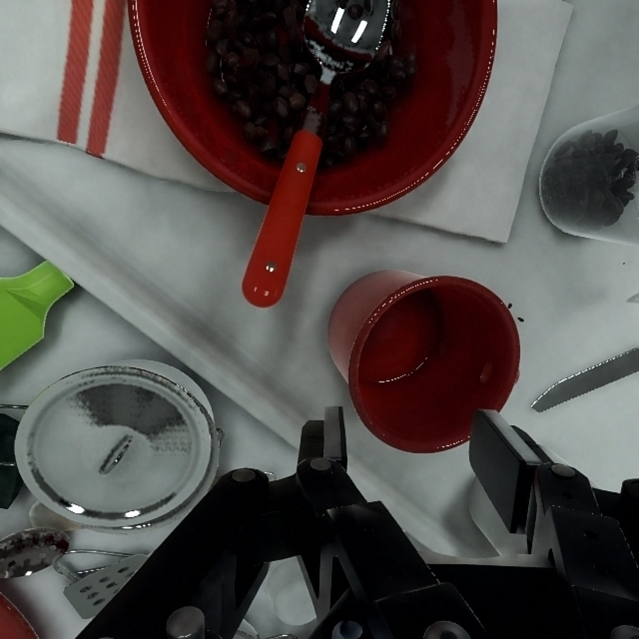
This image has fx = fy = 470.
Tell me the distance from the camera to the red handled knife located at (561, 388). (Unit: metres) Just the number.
0.343
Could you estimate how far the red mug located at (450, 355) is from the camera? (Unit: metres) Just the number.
0.296
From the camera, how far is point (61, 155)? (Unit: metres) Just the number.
0.248
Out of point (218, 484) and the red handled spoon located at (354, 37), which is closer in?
point (218, 484)
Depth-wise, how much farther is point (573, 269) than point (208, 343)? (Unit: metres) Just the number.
0.050
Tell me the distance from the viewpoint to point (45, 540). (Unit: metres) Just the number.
0.297
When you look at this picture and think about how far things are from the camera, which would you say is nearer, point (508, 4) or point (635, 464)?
point (508, 4)
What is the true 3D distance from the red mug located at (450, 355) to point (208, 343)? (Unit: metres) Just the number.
0.150
